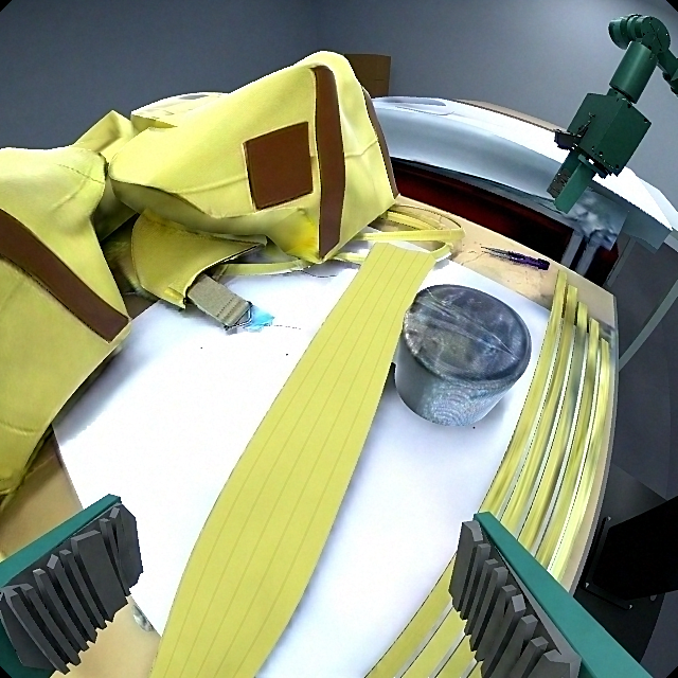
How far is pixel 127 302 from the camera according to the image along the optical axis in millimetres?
336

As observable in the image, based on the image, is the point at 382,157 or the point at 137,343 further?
the point at 382,157

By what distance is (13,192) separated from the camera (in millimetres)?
125

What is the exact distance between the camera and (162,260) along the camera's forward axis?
0.317m

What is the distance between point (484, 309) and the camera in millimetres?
234

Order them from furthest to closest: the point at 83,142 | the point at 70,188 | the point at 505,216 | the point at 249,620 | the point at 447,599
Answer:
the point at 505,216 → the point at 83,142 → the point at 70,188 → the point at 447,599 → the point at 249,620

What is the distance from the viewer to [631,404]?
3.515ft

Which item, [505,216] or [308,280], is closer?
[308,280]

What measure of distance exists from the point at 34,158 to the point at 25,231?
218 mm

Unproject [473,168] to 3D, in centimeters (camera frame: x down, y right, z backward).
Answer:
(-61.3, 48.3, -99.2)

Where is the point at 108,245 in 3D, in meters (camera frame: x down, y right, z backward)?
(-0.157, -0.387, -0.434)

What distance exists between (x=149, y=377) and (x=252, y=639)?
22.9cm

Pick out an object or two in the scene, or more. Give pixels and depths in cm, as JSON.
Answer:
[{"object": "yellow bag", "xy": [314, 138], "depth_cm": 23.9}, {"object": "dark grey cylinder", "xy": [442, 327], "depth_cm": 22.0}, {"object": "yellow strap", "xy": [560, 434], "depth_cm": 22.4}]

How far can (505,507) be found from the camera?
18.9 cm

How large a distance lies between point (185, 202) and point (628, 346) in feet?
5.016

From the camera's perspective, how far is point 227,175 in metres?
0.257

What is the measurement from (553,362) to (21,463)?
1.713ft

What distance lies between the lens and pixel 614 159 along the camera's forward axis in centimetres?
23.2
